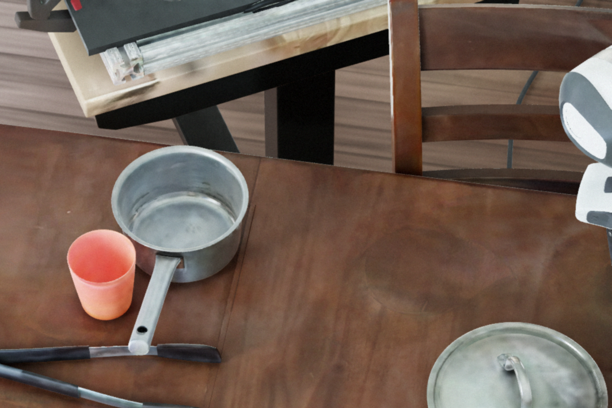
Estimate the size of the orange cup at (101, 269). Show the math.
Real size ≈ 10.2 cm
Edges: (101, 229), (101, 319)
Size in pixels = 319 - 229 = 90 px
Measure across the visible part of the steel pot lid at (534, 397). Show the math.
Real size ≈ 19.4 cm
Edges: (426, 397), (607, 397)
Size in pixels = 607 - 426 = 181 px
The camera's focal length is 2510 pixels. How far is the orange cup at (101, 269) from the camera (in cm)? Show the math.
Distance = focal length × real size / size in pixels = 2510 × 10.2 / 90 = 284.5 cm
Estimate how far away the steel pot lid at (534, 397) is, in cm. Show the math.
Distance = focal length × real size / size in pixels = 2510 × 19.4 / 181 = 269.0 cm
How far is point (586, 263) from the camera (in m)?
2.852
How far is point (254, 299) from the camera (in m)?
2.835
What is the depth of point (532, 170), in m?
2.987
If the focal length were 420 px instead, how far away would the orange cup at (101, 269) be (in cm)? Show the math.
Distance = focal length × real size / size in pixels = 420 × 10.2 / 90 = 47.6 cm
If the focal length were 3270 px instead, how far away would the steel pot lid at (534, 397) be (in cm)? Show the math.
Distance = focal length × real size / size in pixels = 3270 × 19.4 / 181 = 350.5 cm
